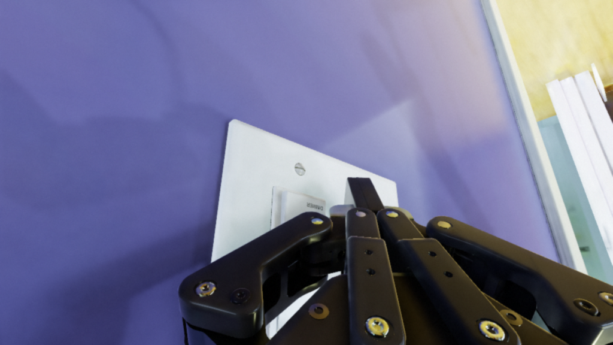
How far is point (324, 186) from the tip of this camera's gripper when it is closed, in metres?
0.018

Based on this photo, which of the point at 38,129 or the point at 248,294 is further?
the point at 38,129

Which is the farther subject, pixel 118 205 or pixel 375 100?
pixel 375 100

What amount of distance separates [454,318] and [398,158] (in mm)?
182

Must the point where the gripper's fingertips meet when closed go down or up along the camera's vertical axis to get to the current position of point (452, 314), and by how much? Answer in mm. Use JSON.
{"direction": "down", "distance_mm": 22}

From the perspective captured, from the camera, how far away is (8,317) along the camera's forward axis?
8.9cm

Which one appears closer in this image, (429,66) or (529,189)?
(429,66)

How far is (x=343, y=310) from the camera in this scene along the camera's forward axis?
82mm

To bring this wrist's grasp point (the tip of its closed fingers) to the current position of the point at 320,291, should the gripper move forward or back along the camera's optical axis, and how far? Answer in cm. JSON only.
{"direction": "back", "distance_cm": 8.2}

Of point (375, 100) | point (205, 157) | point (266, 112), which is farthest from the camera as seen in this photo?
point (375, 100)

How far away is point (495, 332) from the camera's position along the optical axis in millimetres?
70

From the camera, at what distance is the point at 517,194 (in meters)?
0.399

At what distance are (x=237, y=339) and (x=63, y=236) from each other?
0.223ft

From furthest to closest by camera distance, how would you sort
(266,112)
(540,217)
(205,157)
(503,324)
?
(540,217), (266,112), (205,157), (503,324)

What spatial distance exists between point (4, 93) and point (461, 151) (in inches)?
13.56

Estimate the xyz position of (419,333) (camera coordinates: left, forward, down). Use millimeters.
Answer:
(-27, 76, 39)

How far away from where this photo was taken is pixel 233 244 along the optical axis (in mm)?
132

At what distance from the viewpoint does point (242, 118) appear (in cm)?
16.2

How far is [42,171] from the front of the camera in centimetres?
10.4

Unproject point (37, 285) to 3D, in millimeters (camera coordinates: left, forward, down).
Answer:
(80, 94, 34)

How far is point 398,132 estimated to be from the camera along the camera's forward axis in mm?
259

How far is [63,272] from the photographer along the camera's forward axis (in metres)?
0.099

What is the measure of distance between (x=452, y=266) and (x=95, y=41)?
15.4cm

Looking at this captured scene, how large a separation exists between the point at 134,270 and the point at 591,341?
0.136 m

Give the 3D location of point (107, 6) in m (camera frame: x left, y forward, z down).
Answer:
(0.085, 0.135, -0.071)

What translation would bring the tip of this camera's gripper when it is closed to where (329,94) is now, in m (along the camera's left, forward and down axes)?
(0.011, 0.046, -0.065)

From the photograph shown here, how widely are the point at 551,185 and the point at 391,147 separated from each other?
1.179 ft
